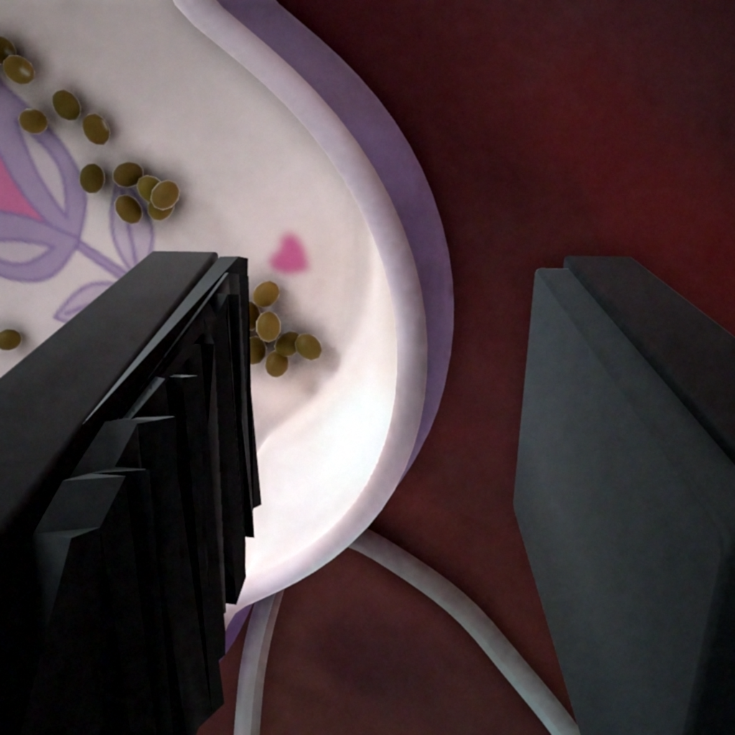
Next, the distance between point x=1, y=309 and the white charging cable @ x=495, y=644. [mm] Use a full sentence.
distance from point x=1, y=309 to the white charging cable @ x=495, y=644 is roughly 104 millimetres
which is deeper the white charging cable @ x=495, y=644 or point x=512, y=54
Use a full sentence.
Between the white charging cable @ x=495, y=644 and point x=512, y=54, the more distant from the lens is the white charging cable @ x=495, y=644.
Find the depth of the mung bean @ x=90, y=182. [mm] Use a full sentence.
From where the picture was taken, the mung bean @ x=90, y=182 is about 124 millimetres away.
